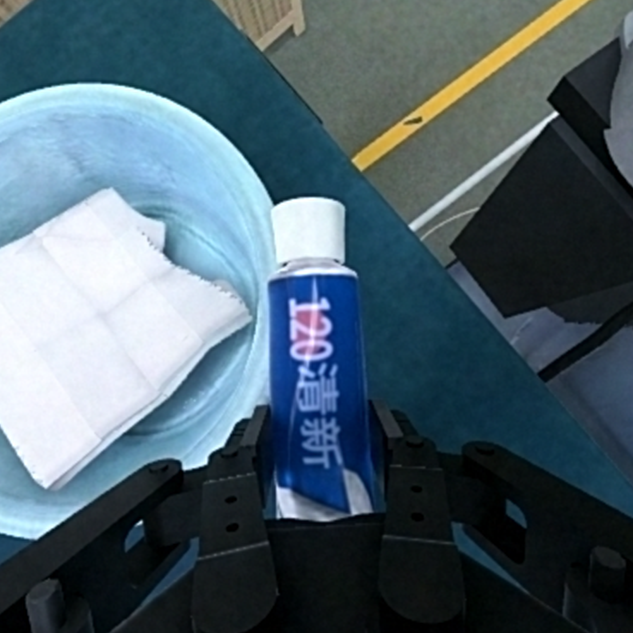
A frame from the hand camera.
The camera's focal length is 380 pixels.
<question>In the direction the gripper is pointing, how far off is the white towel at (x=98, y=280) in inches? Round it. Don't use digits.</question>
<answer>Five inches.</answer>
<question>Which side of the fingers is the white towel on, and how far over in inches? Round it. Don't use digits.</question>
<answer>Left six inches.</answer>
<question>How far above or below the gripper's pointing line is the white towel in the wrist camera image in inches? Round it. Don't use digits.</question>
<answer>Up two inches.</answer>
